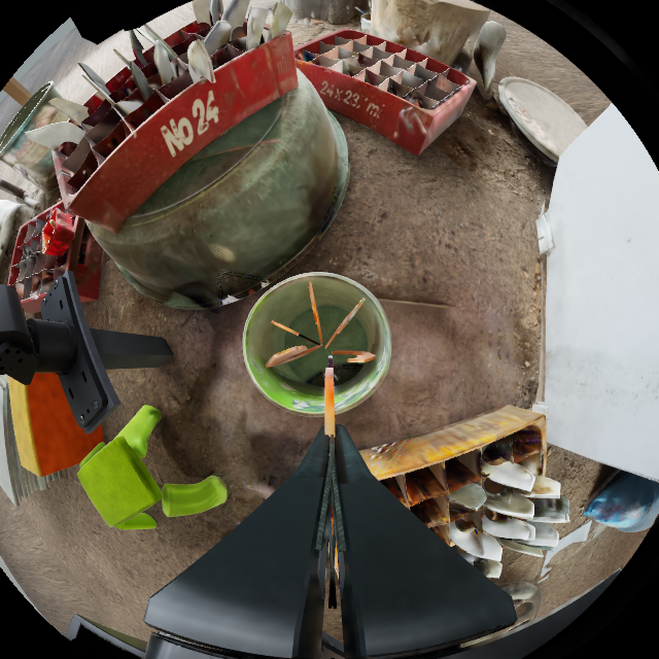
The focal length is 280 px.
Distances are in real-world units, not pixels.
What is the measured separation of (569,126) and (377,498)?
2.978ft

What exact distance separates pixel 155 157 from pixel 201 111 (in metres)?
0.083

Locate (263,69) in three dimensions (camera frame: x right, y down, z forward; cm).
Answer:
(-8.9, -34.9, 25.3)

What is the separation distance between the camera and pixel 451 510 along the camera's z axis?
0.349 meters

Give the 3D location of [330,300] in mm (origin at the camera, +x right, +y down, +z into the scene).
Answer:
(1, -44, 419)

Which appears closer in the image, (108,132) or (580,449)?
(108,132)

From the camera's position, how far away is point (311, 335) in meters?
0.464

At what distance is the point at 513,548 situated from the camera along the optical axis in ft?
0.950

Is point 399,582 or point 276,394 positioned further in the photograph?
point 276,394

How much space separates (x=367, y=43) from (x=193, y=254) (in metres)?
0.689

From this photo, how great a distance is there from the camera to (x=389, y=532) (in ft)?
0.124

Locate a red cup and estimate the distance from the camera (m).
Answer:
(53, 239), 0.344 m

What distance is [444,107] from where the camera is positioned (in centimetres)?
36.6

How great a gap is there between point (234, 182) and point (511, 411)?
21.47 inches

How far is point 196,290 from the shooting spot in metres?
0.451

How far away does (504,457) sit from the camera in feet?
1.152

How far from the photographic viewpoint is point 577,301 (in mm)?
347

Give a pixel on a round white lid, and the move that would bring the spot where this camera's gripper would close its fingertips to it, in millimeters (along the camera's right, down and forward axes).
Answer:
[545,130], offset (501, -502, 297)

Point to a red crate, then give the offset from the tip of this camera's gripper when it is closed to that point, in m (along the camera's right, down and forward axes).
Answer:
[350, 68], offset (0.044, -0.587, 0.310)
